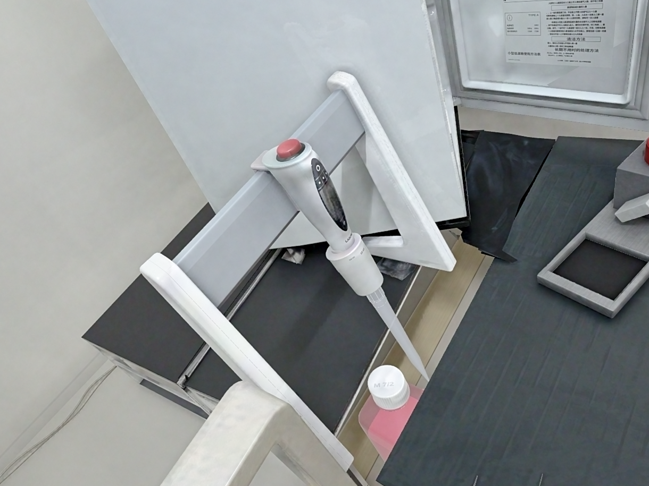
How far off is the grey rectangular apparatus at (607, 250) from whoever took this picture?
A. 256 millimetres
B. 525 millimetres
B

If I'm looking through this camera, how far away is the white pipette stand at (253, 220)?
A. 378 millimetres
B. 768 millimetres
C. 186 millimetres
A

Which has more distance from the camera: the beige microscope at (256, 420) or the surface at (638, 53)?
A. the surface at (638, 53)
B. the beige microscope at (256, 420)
A

